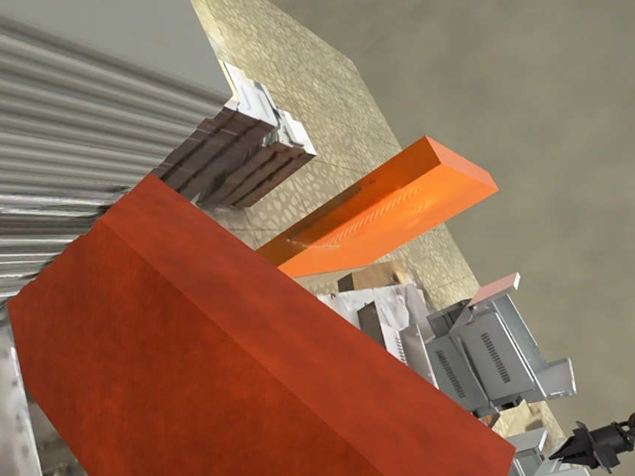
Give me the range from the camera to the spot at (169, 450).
Judging by eye, the spot at (169, 450) is 647 mm from the camera.

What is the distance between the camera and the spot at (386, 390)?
From the lens, the spot at (386, 390) is about 631 mm away.

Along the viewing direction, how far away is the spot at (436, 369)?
Seen from the camera, the spot at (436, 369) lies at a depth of 1062 mm.

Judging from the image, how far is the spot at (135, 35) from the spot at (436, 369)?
The 3D distance between the spot at (135, 35) and the spot at (436, 369) comes to 1016 mm.

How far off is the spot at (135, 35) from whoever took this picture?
The range from the camera to the spot at (135, 35) is 230 mm.

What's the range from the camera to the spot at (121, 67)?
Seen from the camera, the spot at (121, 67) lies at a depth of 220 mm.

